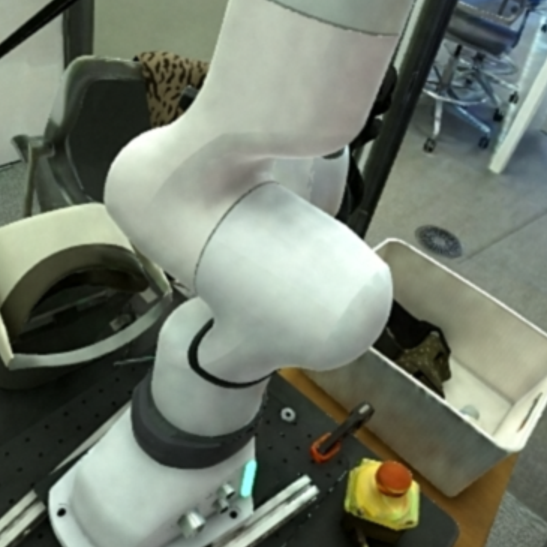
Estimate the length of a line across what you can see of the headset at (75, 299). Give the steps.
Physical span ~ 16.9 cm
Edge pixels: (41, 214), (98, 356)
Apparent span = sqrt((98 - 41)**2 + (356 - 214)**2) = 153 px
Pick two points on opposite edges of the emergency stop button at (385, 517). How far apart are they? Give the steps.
Physical span ~ 8.7 cm
Edge pixels: (341, 513), (417, 521)
Apparent span = sqrt((417 - 341)**2 + (521 - 513)**2) = 76 px
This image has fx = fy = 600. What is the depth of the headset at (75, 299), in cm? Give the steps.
Distance = focal length * physical span / apparent span = 600 * 16.9 / 153 = 66.3 cm
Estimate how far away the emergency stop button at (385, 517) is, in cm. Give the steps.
Distance = focal length * physical span / apparent span = 600 * 8.7 / 76 = 68.7 cm
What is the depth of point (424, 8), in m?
1.334
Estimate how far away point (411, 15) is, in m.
1.357
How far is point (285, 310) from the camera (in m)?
0.404
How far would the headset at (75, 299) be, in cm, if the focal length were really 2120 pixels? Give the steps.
Distance = focal length * physical span / apparent span = 2120 * 16.9 / 153 = 234.2 cm
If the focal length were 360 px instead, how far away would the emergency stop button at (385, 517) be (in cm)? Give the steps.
Distance = focal length * physical span / apparent span = 360 * 8.7 / 76 = 41.2 cm
